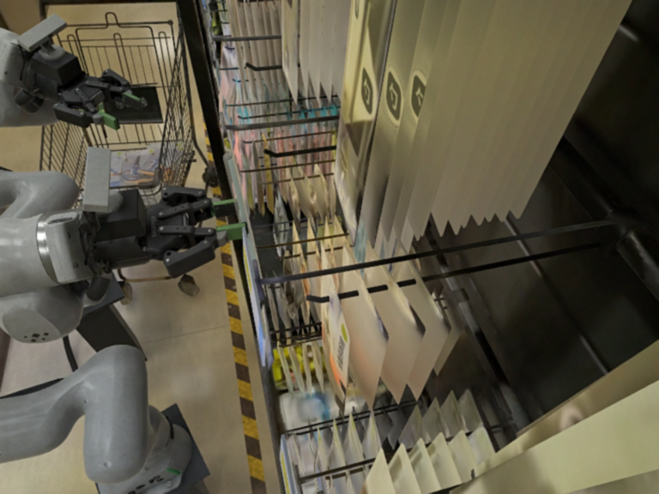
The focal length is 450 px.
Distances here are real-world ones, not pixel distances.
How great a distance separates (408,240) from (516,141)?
347 mm

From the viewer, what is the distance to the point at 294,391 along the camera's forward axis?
5.227 ft

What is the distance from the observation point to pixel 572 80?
0.867 feet

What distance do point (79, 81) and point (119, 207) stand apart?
45.8 centimetres

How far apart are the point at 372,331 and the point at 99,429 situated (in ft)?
2.133

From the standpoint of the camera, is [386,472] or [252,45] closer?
[386,472]

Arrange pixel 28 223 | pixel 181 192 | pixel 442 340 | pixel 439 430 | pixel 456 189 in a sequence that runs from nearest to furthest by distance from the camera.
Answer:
pixel 456 189
pixel 442 340
pixel 28 223
pixel 181 192
pixel 439 430

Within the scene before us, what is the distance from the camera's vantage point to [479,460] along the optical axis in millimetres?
335

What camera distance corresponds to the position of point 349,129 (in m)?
0.288

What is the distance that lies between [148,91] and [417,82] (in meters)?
1.800

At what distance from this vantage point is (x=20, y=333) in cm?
55.4

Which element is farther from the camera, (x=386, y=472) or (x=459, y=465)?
(x=459, y=465)

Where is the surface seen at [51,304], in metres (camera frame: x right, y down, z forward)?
(-0.339, 0.070, 0.549)

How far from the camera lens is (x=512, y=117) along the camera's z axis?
275mm

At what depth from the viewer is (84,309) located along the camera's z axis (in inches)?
53.81

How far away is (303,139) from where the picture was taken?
1.252 metres

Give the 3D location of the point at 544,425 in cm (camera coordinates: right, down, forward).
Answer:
(7.0, 5.8, 14.6)

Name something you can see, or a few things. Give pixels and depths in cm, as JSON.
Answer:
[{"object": "hanging utensil packets", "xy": [463, 82], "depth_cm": 23.2}, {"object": "light blue scissors packet", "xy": [237, 189], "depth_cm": 52.2}, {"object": "hanging card packets", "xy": [396, 352], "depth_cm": 43.2}]
